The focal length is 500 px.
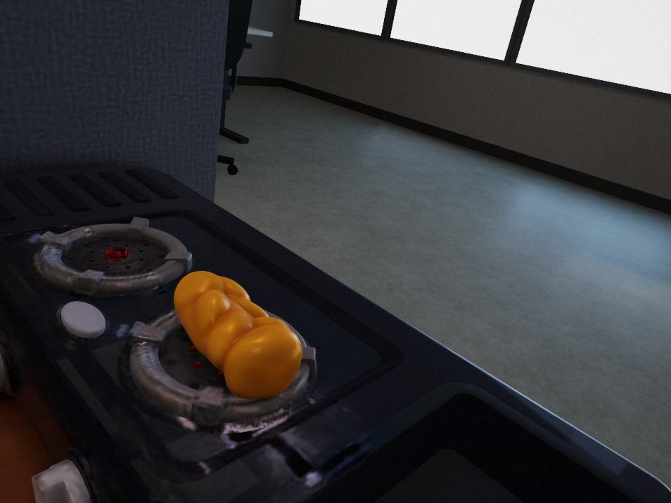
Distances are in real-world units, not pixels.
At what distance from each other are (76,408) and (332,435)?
102mm

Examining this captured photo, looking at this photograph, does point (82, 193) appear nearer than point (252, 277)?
No

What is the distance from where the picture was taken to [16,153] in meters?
0.399

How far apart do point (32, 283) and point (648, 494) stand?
12.12 inches

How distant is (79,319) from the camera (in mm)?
242

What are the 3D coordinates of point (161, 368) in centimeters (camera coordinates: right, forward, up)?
(-7.5, 21.7, -5.0)

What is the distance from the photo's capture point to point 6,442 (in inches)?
8.91

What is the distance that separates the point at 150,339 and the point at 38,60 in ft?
0.926

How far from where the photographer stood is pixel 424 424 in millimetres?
226

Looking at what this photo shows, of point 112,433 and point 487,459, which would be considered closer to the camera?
point 112,433

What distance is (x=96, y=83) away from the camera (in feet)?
1.380

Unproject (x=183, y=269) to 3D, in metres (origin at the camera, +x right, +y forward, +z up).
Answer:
(-0.092, 0.302, -0.011)

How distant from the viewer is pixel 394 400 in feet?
0.759

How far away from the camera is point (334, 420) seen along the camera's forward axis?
0.701ft

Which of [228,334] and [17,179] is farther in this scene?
[17,179]

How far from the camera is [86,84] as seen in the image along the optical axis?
416 mm

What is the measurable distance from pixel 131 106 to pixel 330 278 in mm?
266
